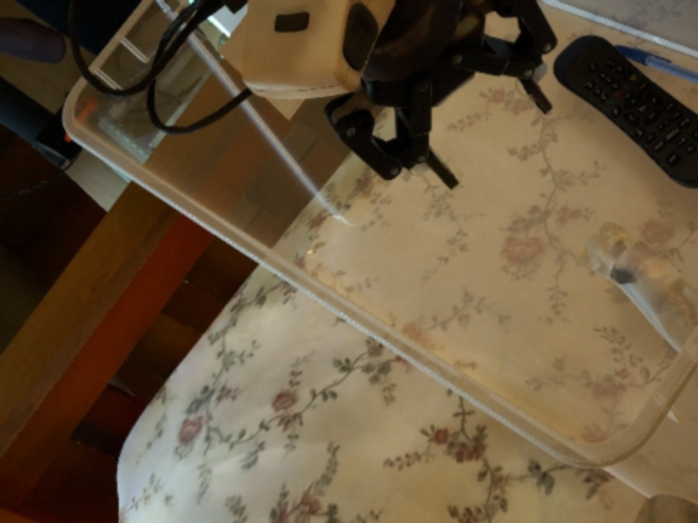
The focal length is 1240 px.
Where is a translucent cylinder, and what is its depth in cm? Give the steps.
Position in the image: (670, 305)
Endpoints: (630, 298), (666, 260)
Apparent size = √((666 − 630)² + (298 − 260)²) = 52 px
Actual size ≈ 3.8 cm
Depth = focal length × actual size ÷ apparent size = 1240 × 3.8 ÷ 52 = 90.6 cm
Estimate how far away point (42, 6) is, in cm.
142.8
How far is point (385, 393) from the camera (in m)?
1.007
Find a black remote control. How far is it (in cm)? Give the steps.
Position in the image: (615, 87)
Endpoints: (623, 133), (662, 88)
Apparent size = √((662 − 623)² + (133 − 88)²) = 60 px
Actual size ≈ 4.7 cm
Depth = focal length × actual size ÷ apparent size = 1240 × 4.7 ÷ 60 = 97.1 cm
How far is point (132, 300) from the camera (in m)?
1.156
